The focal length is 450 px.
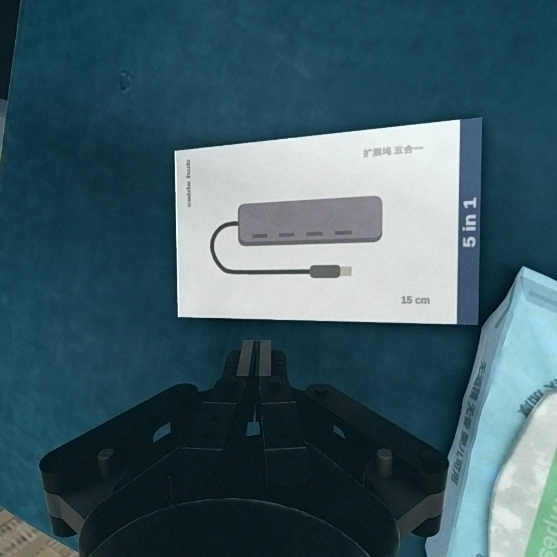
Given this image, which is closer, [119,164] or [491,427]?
[491,427]

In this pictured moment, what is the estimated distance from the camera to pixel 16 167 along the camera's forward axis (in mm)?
376

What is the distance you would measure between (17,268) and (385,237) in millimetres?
306

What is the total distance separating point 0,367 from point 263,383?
32.0 centimetres

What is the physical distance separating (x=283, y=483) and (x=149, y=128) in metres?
0.284

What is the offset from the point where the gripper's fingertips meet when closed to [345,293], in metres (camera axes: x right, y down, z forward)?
(0.050, -0.032, 0.051)

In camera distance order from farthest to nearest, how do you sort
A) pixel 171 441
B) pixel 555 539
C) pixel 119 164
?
pixel 119 164
pixel 555 539
pixel 171 441

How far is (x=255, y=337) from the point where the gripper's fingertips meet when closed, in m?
0.092

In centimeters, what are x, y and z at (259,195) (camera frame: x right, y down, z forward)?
(-1.2, -5.2, 28.5)

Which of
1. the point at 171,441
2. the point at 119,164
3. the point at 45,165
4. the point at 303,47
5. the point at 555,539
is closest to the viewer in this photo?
the point at 171,441

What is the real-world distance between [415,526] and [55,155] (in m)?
0.358

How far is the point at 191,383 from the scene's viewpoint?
1.079 feet

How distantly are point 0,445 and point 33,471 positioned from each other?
0.041 meters

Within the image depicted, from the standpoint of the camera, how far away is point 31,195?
1.220 feet

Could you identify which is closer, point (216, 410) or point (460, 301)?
point (216, 410)

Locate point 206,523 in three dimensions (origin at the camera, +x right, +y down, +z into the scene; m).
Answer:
(-0.013, 0.046, 0.085)

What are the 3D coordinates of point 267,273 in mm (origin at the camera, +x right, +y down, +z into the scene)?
(-7, -3, 286)

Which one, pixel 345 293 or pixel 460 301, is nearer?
pixel 460 301

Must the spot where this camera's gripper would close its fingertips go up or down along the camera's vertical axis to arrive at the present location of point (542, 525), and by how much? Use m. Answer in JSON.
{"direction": "down", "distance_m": 0.075}

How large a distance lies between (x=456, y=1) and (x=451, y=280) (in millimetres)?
158

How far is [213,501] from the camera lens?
3.55 inches

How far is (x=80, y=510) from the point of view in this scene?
0.422 ft

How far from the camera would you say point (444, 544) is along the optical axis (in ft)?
0.808

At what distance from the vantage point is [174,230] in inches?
12.89

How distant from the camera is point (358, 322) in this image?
0.936 feet

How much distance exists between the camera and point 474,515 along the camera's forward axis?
23.2 cm

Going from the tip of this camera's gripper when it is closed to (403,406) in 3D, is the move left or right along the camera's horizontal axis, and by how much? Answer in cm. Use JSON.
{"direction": "right", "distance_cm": 8.7}
